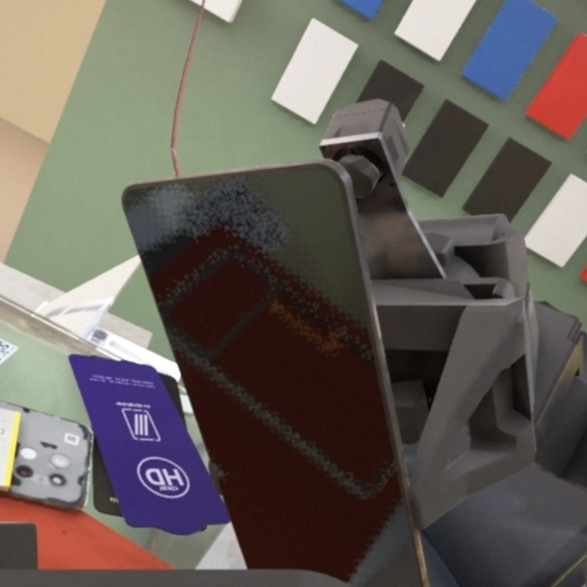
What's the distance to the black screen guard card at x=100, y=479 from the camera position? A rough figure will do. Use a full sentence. From where the picture was taken, the black screen guard card at x=100, y=479 is about 39 cm away.
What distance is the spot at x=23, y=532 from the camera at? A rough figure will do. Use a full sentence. The range from the camera to the spot at x=23, y=532 is 10 cm.
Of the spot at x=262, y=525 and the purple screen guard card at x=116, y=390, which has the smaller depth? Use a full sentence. Of the spot at x=262, y=525 and the purple screen guard card at x=116, y=390, the shallower in depth is the spot at x=262, y=525.
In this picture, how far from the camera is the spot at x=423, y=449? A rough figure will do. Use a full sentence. In camera coordinates, the spot at x=423, y=449 has a depth of 21 cm.
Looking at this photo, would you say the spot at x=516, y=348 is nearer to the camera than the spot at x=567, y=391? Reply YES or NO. YES
